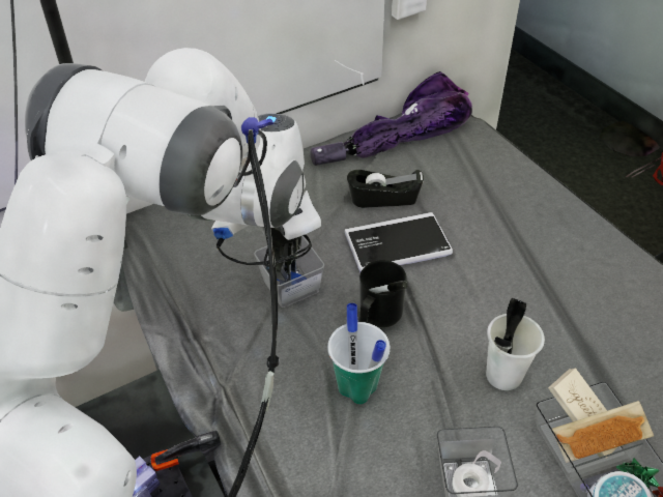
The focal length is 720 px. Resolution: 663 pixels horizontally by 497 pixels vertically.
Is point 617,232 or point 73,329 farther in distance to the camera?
point 617,232

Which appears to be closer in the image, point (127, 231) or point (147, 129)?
point (147, 129)

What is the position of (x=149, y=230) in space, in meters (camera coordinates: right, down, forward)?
(-0.379, -0.038, 1.493)

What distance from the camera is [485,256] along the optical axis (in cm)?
143.1

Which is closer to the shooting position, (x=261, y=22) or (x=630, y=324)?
(x=630, y=324)

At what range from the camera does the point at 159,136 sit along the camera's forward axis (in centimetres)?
64.8

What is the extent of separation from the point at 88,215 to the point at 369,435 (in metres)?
0.693

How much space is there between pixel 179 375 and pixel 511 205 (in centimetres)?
77.9

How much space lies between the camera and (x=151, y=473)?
1058 mm

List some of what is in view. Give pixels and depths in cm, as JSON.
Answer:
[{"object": "black tape dispenser", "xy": [401, 191], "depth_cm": 150.9}, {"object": "purple umbrella", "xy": [442, 110], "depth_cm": 166.1}, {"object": "wooden stamp block", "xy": [595, 441], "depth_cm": 108.1}]

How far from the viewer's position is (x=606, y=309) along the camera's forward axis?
133.3 centimetres

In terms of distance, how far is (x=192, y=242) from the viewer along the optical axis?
1.466 metres

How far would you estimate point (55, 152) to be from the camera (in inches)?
25.57

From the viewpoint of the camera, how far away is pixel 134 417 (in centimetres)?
118.9

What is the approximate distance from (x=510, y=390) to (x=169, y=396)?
57.8cm

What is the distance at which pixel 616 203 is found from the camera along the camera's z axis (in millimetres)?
2607

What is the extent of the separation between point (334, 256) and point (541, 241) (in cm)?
42.3

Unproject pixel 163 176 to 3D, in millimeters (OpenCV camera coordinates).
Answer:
(-152, -65, 648)
